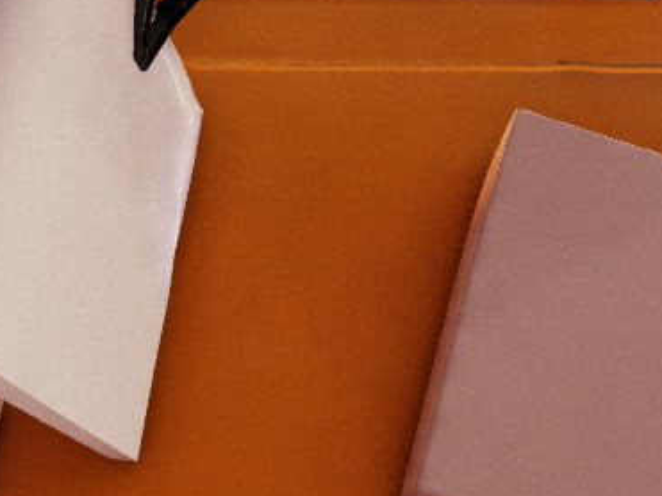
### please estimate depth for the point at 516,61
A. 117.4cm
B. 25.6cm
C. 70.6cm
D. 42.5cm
C

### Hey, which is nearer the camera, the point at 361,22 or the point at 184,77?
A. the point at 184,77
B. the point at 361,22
A

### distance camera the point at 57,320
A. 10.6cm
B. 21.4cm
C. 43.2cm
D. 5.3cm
C

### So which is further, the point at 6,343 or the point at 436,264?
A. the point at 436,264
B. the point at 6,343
A

